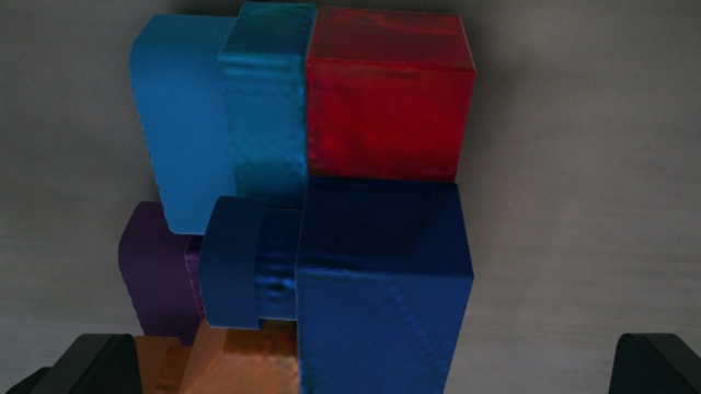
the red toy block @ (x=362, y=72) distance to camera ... 5 in.
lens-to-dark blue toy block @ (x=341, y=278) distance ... 4 in.
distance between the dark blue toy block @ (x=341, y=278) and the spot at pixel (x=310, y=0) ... 3 in.
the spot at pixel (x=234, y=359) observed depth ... 5 in.
